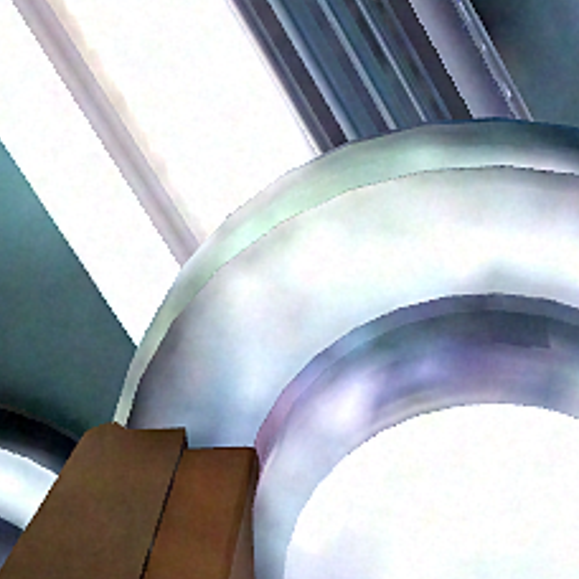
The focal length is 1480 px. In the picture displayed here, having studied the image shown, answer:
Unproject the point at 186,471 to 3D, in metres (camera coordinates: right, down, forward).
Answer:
(-0.004, 0.007, 0.061)

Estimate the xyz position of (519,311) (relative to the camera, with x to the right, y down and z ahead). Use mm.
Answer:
(9, 1, 60)

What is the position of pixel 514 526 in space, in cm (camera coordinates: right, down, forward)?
(0.9, 0.9, 5.8)

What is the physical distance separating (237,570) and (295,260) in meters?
0.013

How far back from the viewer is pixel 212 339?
0.203 ft

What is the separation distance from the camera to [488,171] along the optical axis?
0.058 metres

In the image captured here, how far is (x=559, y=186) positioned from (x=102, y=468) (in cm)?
2.2

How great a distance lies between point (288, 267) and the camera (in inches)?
2.38

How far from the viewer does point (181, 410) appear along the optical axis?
0.063 metres

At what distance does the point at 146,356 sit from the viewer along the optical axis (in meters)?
0.063

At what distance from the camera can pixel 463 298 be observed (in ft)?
0.197

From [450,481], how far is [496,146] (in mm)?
13

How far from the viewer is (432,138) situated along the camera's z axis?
0.060m

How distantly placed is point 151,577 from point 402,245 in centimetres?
1.6

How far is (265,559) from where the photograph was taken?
0.197 ft

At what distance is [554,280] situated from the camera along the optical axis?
60 millimetres
